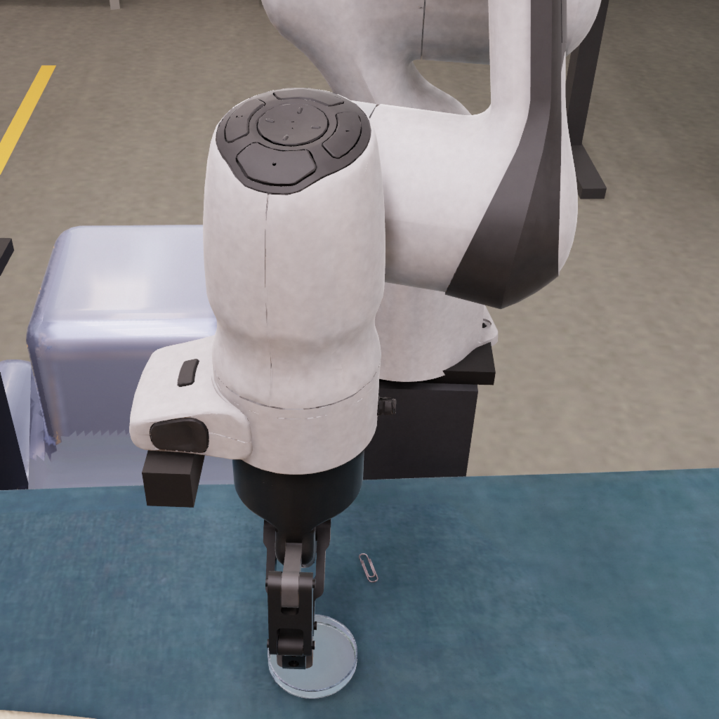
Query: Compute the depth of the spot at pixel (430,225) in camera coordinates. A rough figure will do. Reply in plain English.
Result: The spot at pixel (430,225) sits about 19 in away.
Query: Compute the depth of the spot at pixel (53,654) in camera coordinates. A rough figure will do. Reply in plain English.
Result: The spot at pixel (53,654) sits about 26 in away.
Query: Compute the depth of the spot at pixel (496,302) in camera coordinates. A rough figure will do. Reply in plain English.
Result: The spot at pixel (496,302) sits about 20 in away.
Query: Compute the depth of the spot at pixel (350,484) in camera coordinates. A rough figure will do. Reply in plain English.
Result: The spot at pixel (350,484) sits about 21 in away.
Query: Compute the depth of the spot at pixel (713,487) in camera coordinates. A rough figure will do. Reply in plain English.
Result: The spot at pixel (713,487) sits about 32 in away.
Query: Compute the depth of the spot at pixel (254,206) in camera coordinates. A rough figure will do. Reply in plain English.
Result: The spot at pixel (254,206) sits about 16 in away.
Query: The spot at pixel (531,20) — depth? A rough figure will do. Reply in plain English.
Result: 18 in.
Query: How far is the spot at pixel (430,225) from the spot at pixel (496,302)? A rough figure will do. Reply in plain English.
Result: About 2 in apart.
